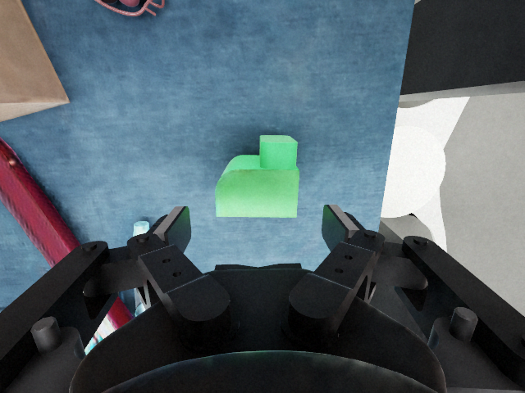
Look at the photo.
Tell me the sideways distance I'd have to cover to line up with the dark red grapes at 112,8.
left by 4.0 inches
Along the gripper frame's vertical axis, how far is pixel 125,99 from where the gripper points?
up by 2.9 inches
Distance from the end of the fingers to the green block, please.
1.3 inches
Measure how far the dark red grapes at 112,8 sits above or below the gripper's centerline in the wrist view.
up by 5.3 inches
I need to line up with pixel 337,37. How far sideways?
right by 2.7 inches
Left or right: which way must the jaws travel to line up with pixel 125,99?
left
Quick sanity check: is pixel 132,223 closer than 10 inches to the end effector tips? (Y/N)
Y
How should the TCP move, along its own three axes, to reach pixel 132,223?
left by 5.1 inches, then down by 1.8 inches, then forward by 3.7 inches
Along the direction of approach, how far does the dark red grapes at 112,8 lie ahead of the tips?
2.9 inches
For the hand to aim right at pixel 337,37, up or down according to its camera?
up
